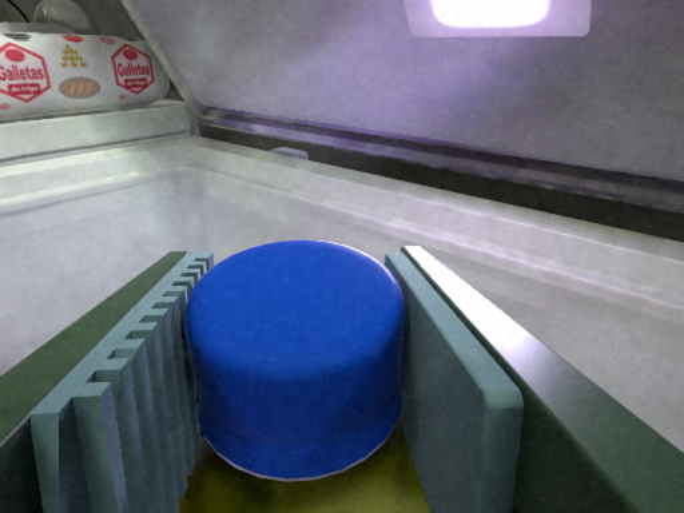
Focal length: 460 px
which of the surface at (x=210, y=6) and the surface at (x=63, y=75) does the camera see from farther away
Reply in plain English. -> It's the surface at (x=63, y=75).
In terms of distance to the camera, which is greater: the surface at (x=3, y=319) or the surface at (x=675, y=393)? Reply in plain English. -> The surface at (x=3, y=319).
The surface at (x=36, y=298) — depth? Round it. Reply in plain English. -> Looks like 21 in.
Of the surface at (x=334, y=273) and the surface at (x=163, y=19), which is a longer way from the camera? Reply in plain English. -> The surface at (x=163, y=19), I'd say.
How far off is the surface at (x=63, y=75) from the surface at (x=3, y=319)? Round it. Reply in plain English. -> Estimated: 12 in.
What's the 3D distance the surface at (x=36, y=298) to the surface at (x=163, y=19)? Round it. Reply in plain English. -> approx 14 in
